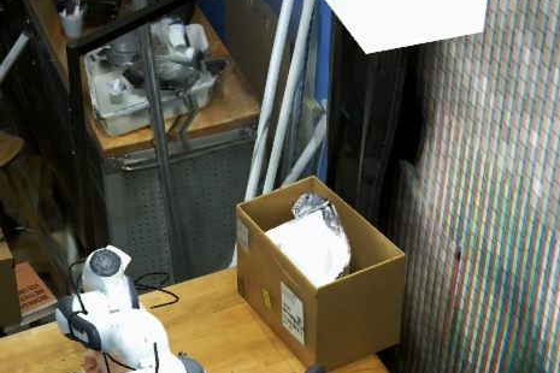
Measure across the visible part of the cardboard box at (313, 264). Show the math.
True span: about 53.6 cm
Endpoints: (254, 198), (388, 347)
Span in the image = sqrt((388 - 254)^2 + (347 - 198)^2) = 200 px
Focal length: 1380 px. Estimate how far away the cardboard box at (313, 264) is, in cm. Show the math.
Depth = focal length * true span / span in the image = 1380 * 53.6 / 200 = 369.8 cm
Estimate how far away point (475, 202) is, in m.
3.487
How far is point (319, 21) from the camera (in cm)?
435.3
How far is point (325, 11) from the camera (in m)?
4.268
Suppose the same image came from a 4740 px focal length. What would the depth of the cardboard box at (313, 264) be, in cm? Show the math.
Depth = focal length * true span / span in the image = 4740 * 53.6 / 200 = 1270.3 cm
